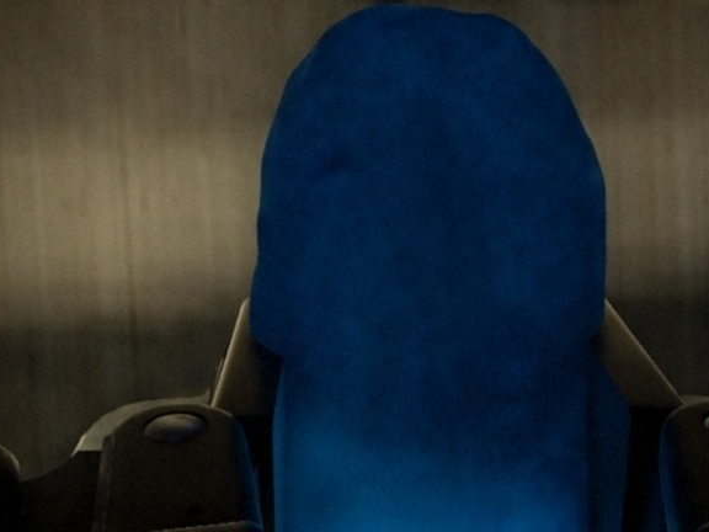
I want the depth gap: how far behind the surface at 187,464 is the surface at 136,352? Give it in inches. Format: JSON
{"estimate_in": 3.7}
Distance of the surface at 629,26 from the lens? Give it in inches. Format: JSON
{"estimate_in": 6.6}
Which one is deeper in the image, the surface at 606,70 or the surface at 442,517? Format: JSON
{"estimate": "surface at 606,70"}
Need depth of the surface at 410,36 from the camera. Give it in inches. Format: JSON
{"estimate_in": 3.8}
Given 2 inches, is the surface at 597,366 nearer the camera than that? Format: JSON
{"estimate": false}
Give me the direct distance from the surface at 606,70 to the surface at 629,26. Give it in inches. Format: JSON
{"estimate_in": 0.3}
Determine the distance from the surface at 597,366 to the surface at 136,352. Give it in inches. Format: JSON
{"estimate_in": 3.6}
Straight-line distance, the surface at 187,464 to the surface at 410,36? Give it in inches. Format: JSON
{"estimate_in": 1.9}
